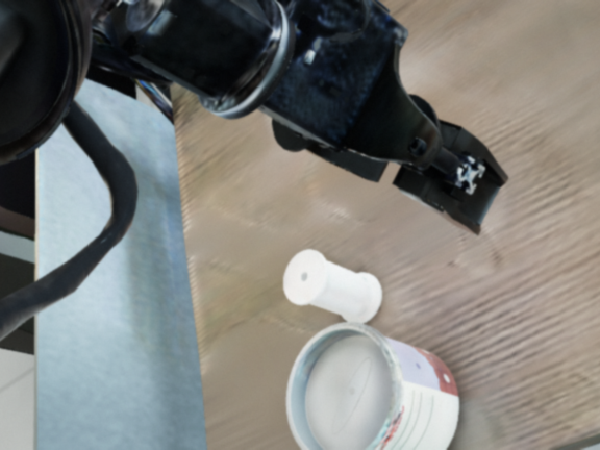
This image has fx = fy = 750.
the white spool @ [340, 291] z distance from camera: 0.401 m
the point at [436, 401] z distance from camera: 0.354 m
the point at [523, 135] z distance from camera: 0.395 m
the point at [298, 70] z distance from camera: 0.234 m
